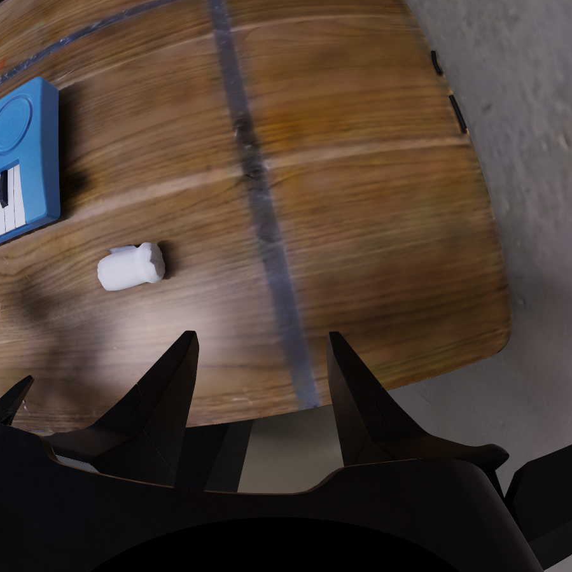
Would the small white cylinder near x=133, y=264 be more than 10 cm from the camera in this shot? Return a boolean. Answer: true
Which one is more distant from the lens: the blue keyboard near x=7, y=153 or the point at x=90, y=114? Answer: the point at x=90, y=114
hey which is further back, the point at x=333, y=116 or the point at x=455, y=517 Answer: the point at x=333, y=116
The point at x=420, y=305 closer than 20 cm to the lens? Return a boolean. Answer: false
